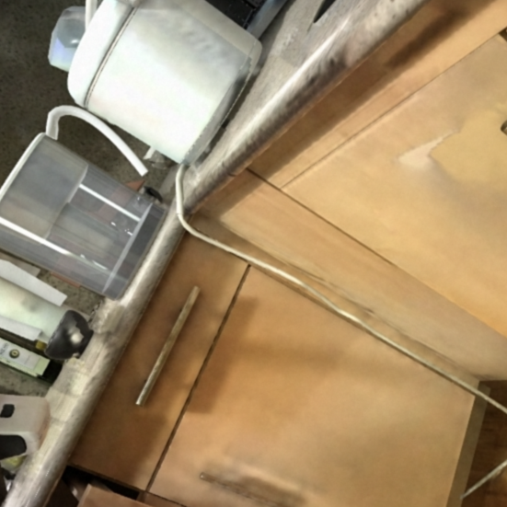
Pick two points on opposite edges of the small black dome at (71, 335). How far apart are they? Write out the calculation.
True span ≈ 9.2 cm
Edge pixels: (58, 359), (83, 316)
Span in pixels = √((83 − 58)² + (359 − 316)²) = 50 px
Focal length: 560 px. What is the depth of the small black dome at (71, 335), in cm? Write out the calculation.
Depth = focal length × true span ÷ span in pixels = 560 × 9.2 ÷ 50 = 103.0 cm
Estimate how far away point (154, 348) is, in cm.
89.8
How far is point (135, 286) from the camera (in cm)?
88.9
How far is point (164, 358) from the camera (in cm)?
87.3
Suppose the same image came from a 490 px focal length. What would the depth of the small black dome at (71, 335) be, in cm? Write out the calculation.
Depth = focal length × true span ÷ span in pixels = 490 × 9.2 ÷ 50 = 90.2 cm
